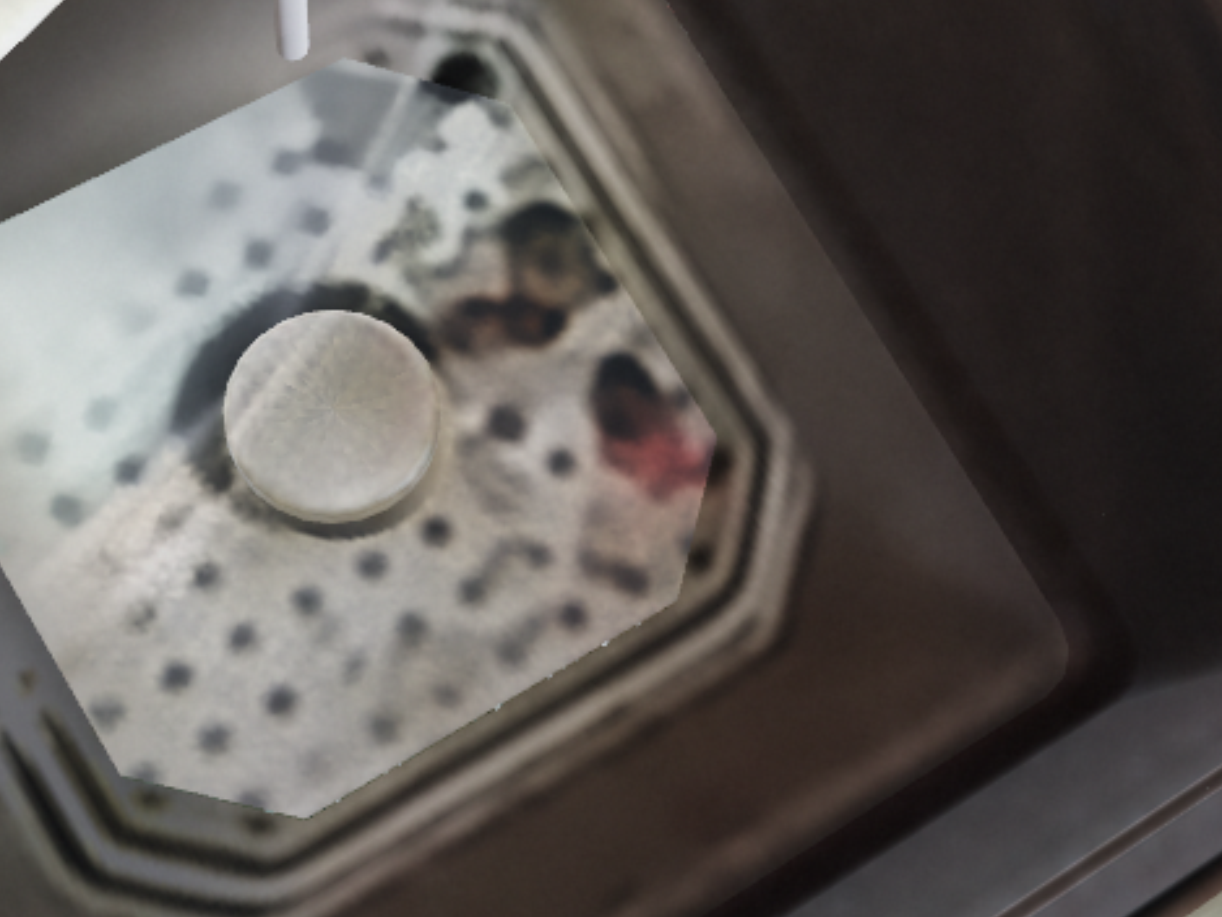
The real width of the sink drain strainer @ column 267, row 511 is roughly 0.11 m.
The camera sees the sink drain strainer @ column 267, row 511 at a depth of 0.39 m.
